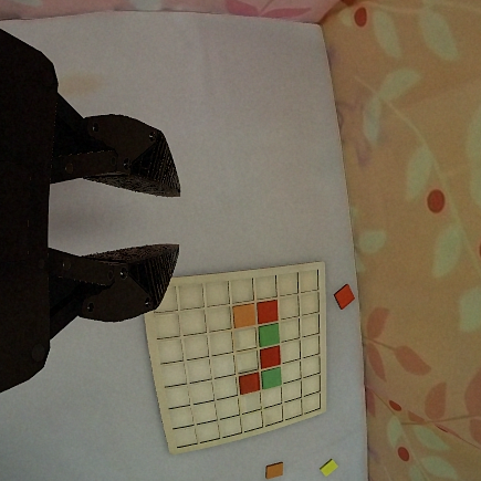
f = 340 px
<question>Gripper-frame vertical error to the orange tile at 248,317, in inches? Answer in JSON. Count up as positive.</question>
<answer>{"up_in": -4}</answer>
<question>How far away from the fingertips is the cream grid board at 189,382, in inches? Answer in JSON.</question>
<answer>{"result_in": 9}</answer>
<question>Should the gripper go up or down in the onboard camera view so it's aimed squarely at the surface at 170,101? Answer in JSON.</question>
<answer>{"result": "up"}</answer>
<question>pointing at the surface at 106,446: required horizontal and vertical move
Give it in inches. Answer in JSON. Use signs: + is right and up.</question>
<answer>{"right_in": -6, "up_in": -10}</answer>
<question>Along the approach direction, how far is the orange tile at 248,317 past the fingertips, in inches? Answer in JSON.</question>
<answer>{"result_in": 7}</answer>
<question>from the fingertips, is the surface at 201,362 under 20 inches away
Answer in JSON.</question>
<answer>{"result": true}</answer>
